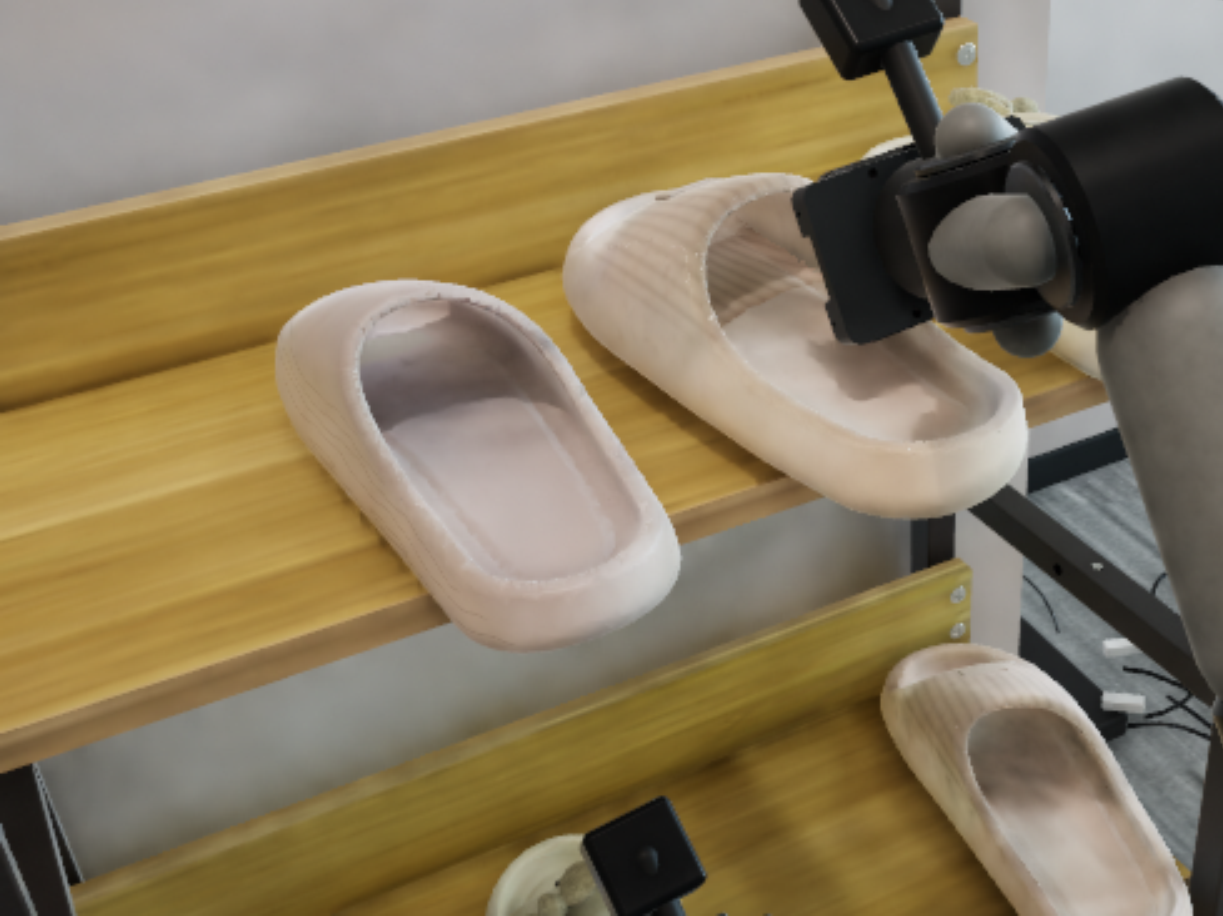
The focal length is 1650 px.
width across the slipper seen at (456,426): 10 cm
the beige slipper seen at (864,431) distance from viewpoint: 64 cm
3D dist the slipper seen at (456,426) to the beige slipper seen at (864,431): 17 cm
